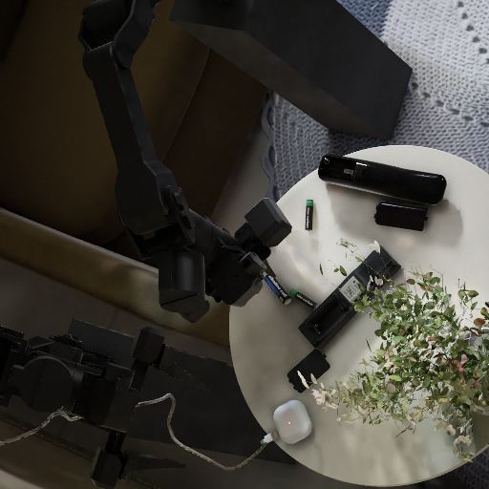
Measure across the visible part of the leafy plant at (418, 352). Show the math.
Real span: about 16.9 cm
Edges: (394, 420), (443, 284)
Span in pixels = sqrt((443 - 394)^2 + (420 - 284)^2) = 145 px
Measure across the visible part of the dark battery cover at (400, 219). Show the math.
Real span: about 3.3 cm
Edges: (399, 228), (402, 203)
Span in pixels = sqrt((402 - 399)^2 + (228 - 203)^2) = 25 px
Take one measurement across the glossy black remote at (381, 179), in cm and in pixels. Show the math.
Real span: about 4.0 cm
Edges: (379, 193), (385, 164)
Span in pixels = sqrt((385 - 379)^2 + (193 - 164)^2) = 30 px
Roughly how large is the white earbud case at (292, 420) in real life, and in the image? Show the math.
Real span: about 5.3 cm
Edges: (285, 403), (300, 440)
Span in pixels = sqrt((300 - 285)^2 + (440 - 403)^2) = 40 px
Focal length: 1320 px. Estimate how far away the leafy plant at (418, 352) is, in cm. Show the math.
Distance = focal length * real span / span in pixels = 1320 * 16.9 / 145 = 153.8 cm
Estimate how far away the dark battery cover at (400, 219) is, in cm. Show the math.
Distance = focal length * real span / span in pixels = 1320 * 3.3 / 25 = 174.2 cm
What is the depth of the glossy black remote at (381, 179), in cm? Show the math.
Distance = focal length * real span / span in pixels = 1320 * 4.0 / 30 = 176.0 cm
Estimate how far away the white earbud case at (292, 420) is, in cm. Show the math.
Distance = focal length * real span / span in pixels = 1320 * 5.3 / 40 = 174.9 cm
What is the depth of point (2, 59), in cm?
246.8
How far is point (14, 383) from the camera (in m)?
1.389
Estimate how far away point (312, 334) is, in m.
1.762
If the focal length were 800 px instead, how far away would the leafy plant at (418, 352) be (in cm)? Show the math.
Distance = focal length * real span / span in pixels = 800 * 16.9 / 145 = 93.2 cm
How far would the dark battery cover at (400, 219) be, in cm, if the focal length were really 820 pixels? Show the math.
Distance = focal length * real span / span in pixels = 820 * 3.3 / 25 = 108.2 cm
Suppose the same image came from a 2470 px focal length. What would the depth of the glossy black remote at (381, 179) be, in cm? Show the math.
Distance = focal length * real span / span in pixels = 2470 * 4.0 / 30 = 329.3 cm
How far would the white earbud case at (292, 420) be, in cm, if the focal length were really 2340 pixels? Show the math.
Distance = focal length * real span / span in pixels = 2340 * 5.3 / 40 = 310.1 cm
